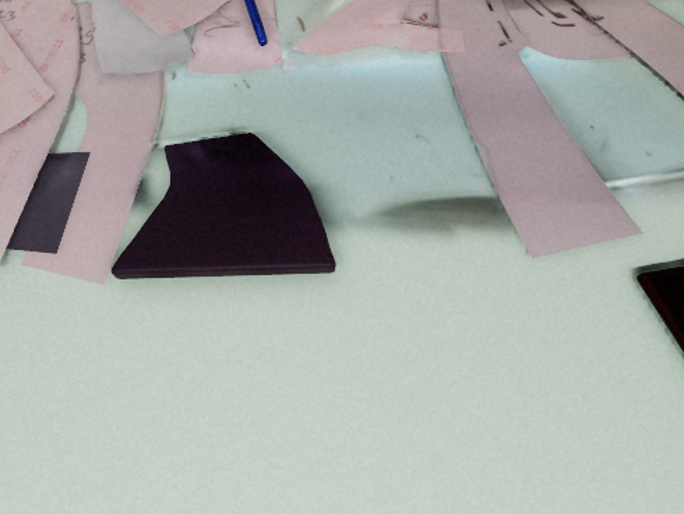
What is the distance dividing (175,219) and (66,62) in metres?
0.167

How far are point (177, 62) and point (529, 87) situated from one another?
0.245 m

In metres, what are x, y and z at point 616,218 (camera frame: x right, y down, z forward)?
(0.145, -0.025, 0.298)

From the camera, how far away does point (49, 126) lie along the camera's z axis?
244 mm

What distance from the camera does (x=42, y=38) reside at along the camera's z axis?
27.2 cm

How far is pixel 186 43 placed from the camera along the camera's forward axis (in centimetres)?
29.4

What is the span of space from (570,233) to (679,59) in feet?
0.584

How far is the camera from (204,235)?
0.227 metres

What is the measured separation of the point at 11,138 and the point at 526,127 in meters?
0.338

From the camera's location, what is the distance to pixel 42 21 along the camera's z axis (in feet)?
0.912

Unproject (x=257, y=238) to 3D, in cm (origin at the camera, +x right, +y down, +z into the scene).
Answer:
(-5.3, -1.1, 23.3)

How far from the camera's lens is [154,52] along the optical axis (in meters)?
0.285

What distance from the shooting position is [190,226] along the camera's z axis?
227 millimetres

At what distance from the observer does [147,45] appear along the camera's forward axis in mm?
287

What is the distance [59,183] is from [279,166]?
5.47 inches

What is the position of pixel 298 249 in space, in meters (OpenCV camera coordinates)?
(-0.031, -0.005, 0.235)

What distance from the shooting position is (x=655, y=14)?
0.381 meters

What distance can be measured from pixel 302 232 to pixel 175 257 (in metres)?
0.071
